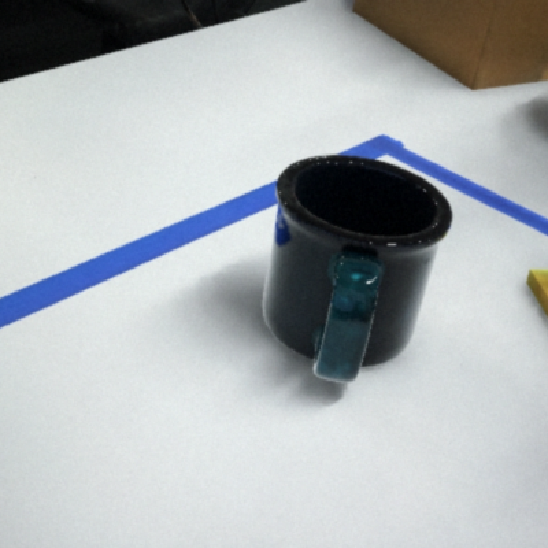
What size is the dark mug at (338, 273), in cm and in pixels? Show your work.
True span ≈ 13.1 cm
Edges: (310, 358), (378, 160)
Apparent span = √((378 - 310)² + (358 - 160)²) = 209 px
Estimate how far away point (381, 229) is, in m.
0.732
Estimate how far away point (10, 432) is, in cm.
59.6
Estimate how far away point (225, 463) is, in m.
0.604
